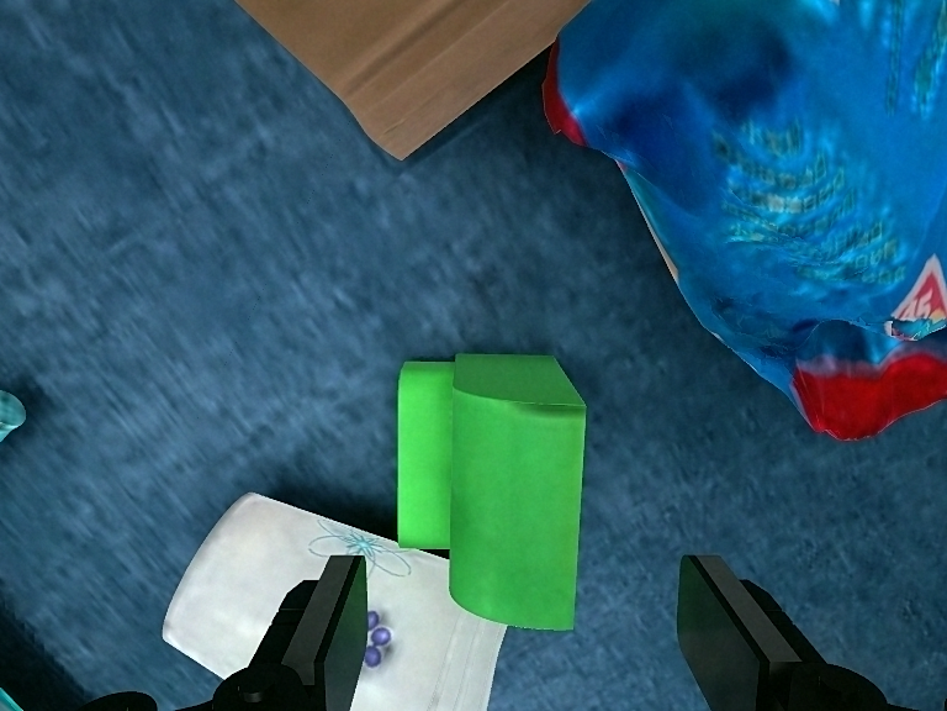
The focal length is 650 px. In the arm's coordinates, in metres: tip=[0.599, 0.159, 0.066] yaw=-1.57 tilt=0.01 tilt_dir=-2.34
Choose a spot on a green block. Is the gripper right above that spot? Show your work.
Green block: at (458, 475)
Where the gripper would land: (512, 525)
Offset right in the image ~ -0.014 m
Offset up in the image ~ 0.010 m
Image right, in the arm's axes = (cos(yaw), sin(yaw)) = (cos(-1.57), sin(-1.57)) = (0.001, -1.000)
Image up, in the arm's axes = (-sin(yaw), cos(yaw)) = (1.000, 0.001)
Move = offset right * image right + offset up * image up = -0.014 * (0.001, -1.000) + 0.010 * (1.000, 0.001) = (0.010, 0.014) m
Goal = tip + move = (0.599, 0.159) + (0.010, 0.014) = (0.609, 0.173) m
Distance to move = sqrt(0.010**2 + 0.014**2) = 0.017 m
Lined up (within 0.02 m)? 0.017 < 0.02, so yes
